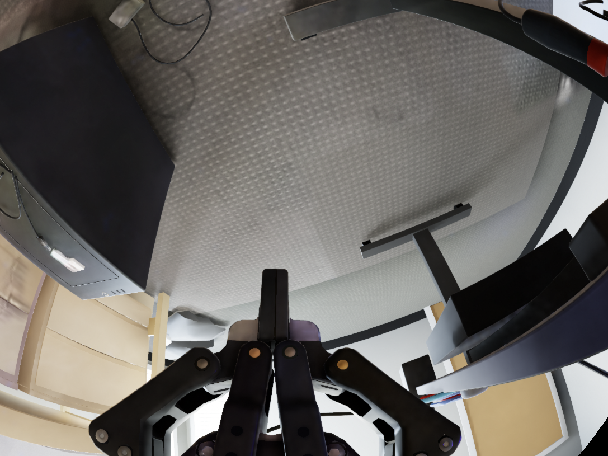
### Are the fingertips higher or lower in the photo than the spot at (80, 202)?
Lower

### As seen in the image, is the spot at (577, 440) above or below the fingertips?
Below

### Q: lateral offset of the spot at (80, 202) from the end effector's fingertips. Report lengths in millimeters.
Left 354 millimetres

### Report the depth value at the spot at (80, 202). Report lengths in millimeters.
376 millimetres

